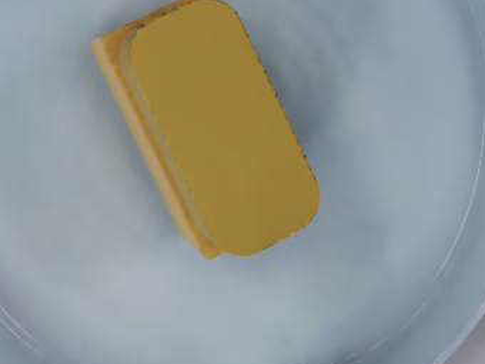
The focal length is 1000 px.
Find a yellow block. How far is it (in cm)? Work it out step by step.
Location: (228, 159)
Opposite edges: (154, 11), (267, 248)
Size in pixels = √((267 - 154)² + (248 - 11)²) = 263 px
Physical size ≈ 6.0 cm
Depth = focal length · physical size / size in pixels = 1000 · 6.0 / 263 = 22.8 cm
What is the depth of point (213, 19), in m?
0.23
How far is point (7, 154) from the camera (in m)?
0.28
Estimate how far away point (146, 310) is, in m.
0.28
